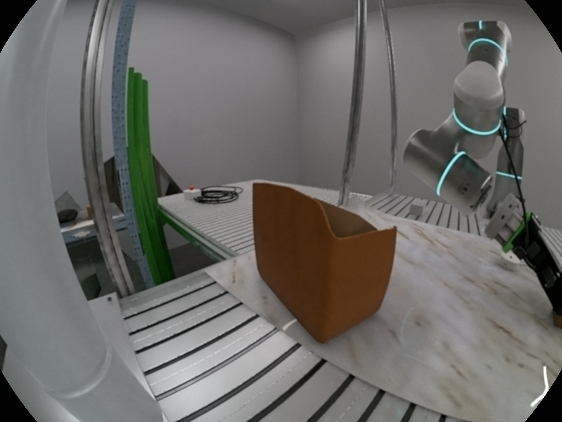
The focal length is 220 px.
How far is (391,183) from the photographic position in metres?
1.032

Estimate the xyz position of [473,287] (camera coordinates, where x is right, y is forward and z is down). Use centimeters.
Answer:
(36.5, 29.1, 14.5)

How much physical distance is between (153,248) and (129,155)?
0.457m

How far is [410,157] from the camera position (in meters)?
0.382

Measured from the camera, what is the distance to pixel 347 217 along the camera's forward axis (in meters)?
0.213

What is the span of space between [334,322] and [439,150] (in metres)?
0.349

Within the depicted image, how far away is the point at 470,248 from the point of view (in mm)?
433

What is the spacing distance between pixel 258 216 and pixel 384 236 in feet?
0.598

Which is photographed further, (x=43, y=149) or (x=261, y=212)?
(x=261, y=212)

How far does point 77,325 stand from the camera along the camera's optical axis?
7.4 cm

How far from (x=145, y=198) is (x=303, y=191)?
34.97 inches

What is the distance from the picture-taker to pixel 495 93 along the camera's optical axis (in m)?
0.197

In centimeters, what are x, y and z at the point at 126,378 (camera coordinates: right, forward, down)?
(-11.3, 10.1, 12.2)

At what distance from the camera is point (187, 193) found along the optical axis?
120.6 centimetres

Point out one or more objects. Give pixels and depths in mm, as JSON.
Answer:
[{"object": "orange-brown open box", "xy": [333, 254], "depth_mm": 193}]

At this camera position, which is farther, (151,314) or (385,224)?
(385,224)

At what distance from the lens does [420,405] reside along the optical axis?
130mm

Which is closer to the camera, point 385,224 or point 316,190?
point 385,224
